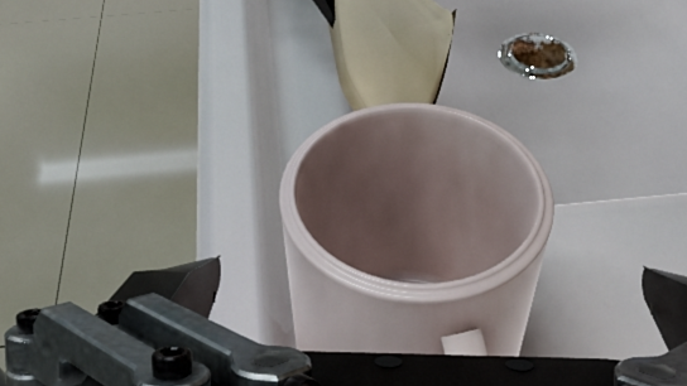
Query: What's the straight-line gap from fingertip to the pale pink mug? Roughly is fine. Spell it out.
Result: Ten centimetres
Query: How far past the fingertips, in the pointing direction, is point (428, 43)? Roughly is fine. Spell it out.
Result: Eighteen centimetres
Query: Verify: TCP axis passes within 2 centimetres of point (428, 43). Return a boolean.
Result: False
